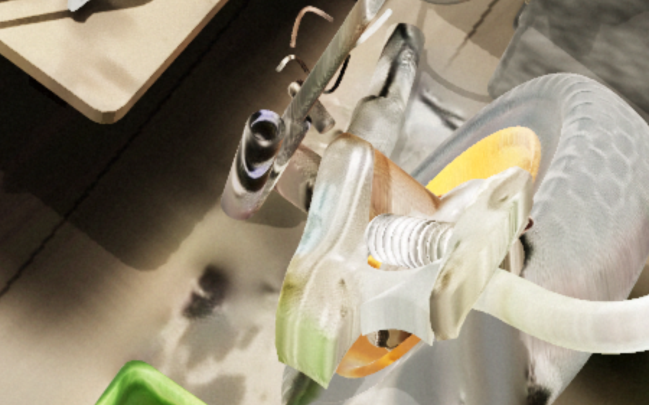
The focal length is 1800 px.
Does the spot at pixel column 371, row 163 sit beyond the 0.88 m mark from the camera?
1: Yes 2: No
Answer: 1
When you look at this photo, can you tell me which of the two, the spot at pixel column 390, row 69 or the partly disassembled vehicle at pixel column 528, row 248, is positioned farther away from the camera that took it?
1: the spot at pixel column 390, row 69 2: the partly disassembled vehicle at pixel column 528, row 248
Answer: 1
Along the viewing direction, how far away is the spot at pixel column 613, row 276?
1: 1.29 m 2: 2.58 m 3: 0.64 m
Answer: 1
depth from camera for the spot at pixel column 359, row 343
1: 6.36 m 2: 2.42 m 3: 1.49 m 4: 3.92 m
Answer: 3
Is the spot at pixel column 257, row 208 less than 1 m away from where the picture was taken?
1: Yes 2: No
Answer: 2
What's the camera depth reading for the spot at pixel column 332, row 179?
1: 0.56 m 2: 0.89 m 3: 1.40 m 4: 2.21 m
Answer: 3
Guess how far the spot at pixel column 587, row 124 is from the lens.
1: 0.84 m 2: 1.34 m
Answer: 2
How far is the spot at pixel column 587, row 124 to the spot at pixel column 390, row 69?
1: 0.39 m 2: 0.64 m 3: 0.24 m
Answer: 1
